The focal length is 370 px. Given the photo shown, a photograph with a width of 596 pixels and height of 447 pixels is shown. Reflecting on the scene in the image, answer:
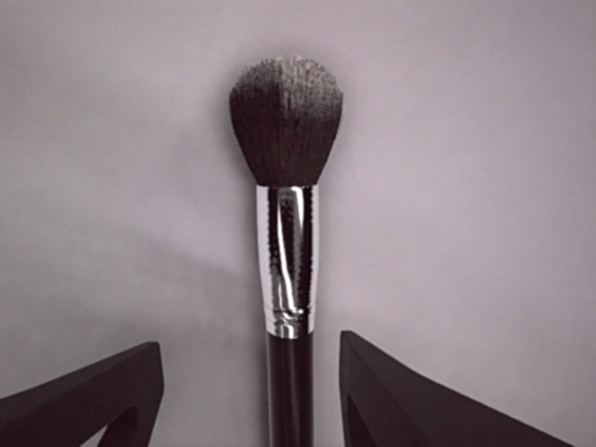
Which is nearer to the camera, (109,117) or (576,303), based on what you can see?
(109,117)

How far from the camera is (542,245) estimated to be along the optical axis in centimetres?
16.5

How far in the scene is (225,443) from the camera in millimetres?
142

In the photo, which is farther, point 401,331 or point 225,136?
point 401,331

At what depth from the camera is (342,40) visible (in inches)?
5.04

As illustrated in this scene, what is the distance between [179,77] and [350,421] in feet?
0.35

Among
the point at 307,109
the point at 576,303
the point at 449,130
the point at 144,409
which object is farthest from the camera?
the point at 576,303

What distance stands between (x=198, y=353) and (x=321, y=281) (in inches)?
2.02

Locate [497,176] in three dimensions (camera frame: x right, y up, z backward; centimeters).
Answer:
(8.2, 1.9, -15.3)

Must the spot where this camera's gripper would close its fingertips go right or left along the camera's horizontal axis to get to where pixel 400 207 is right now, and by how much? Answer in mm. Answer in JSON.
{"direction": "right", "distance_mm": 51}

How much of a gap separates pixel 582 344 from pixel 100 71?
233 mm

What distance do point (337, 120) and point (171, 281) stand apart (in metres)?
0.08

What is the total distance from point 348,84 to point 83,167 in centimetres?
9.1

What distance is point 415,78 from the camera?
137 millimetres

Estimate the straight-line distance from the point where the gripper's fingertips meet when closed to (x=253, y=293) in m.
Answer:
0.04

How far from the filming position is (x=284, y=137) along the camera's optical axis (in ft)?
0.34

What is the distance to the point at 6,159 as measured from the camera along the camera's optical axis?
0.358 feet

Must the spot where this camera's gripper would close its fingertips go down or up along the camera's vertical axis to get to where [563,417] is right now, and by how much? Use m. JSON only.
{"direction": "down", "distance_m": 0.064}

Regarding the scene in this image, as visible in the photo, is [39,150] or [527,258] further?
[527,258]

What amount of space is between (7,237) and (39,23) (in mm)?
63

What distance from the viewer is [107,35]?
11.0 centimetres

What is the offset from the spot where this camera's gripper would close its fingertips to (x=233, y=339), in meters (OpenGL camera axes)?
(-0.012, -0.009, -0.045)

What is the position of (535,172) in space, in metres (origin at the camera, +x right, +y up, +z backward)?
(0.100, 0.021, -0.157)

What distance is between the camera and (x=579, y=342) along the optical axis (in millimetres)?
180

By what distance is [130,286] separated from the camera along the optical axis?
12.4 cm

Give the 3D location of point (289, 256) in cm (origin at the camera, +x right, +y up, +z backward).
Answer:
(-0.3, -1.0, -11.5)

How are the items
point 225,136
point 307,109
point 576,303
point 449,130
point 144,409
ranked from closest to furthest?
point 144,409, point 307,109, point 225,136, point 449,130, point 576,303
